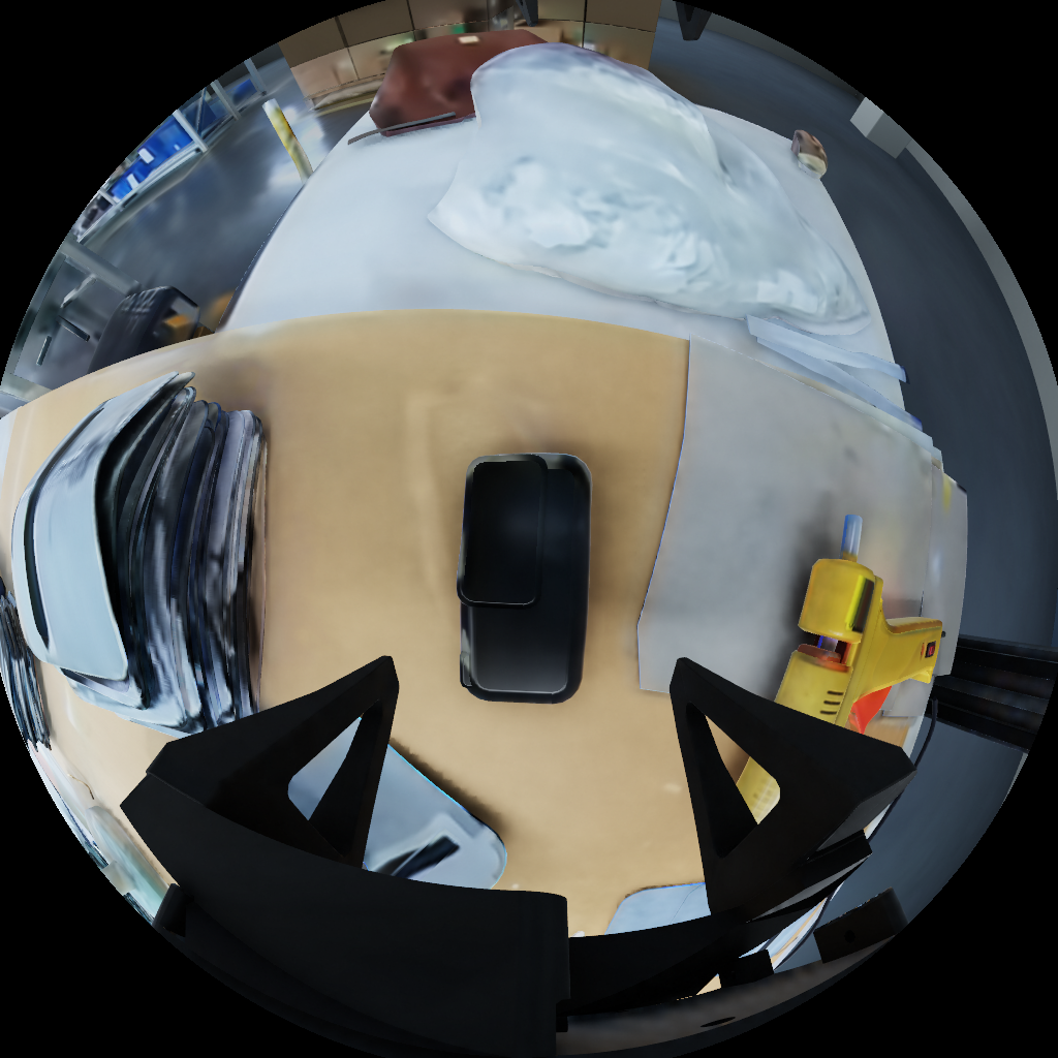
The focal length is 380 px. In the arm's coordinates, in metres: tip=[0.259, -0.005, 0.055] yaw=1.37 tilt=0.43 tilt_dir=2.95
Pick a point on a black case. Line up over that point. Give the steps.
Black case: at (532, 526)
Spot straight below the gripper: (535, 647)
Gap right in the image: about -0.001 m
Gap up in the image: about 0.050 m
Image right, in the arm's axes = (cos(yaw), sin(yaw)) = (cos(1.37), sin(1.37)) = (0.199, 0.980)
Image up, in the arm's axes = (-sin(yaw), cos(yaw)) = (-0.980, 0.199)
Move = gap right * image right + gap up * image up = -0.001 * (0.199, 0.980) + 0.050 * (-0.980, 0.199) = (-0.049, 0.009) m
Target = tip + move = (0.259, -0.005) + (-0.049, 0.009) = (0.210, 0.004) m
Distance to move = sqrt((-0.049)^2 + 0.009^2) = 0.050 m
Already lined up (within 0.02 m)? 0.050 >= 0.02, so no
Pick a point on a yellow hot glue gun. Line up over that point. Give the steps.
Yellow hot glue gun: at (839, 656)
Spot straight below the gripper: (535, 647)
Gap right in the image: about 0.153 m
Gap up in the image: about -0.015 m
Image right, in the arm's axes = (cos(yaw), sin(yaw)) = (cos(1.37), sin(1.37)) = (0.199, 0.980)
Image up, in the arm's axes = (-sin(yaw), cos(yaw)) = (-0.980, 0.199)
Move = gap right * image right + gap up * image up = 0.153 * (0.199, 0.980) + (-0.015) * (-0.980, 0.199) = (0.045, 0.147) m
Target = tip + move = (0.259, -0.005) + (0.045, 0.147) = (0.304, 0.142) m
Distance to move = sqrt(0.045^2 + 0.147^2) = 0.154 m
Already lined up (within 0.02 m)? 0.154 >= 0.02, so no
